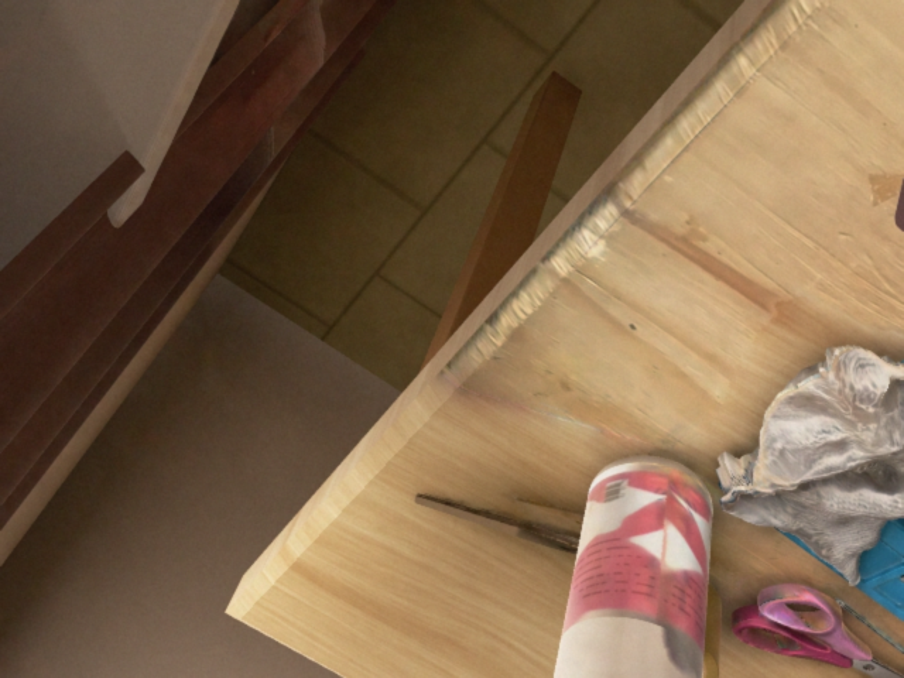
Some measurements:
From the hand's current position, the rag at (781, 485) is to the right.
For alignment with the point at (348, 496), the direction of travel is left.
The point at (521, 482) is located 39.2 cm from the end effector's fingertips.
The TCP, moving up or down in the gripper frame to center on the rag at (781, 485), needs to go 22.3 cm down.
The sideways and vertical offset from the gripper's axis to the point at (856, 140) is 14.5 cm right and 7.5 cm down.
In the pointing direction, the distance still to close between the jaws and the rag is 21.1 cm.
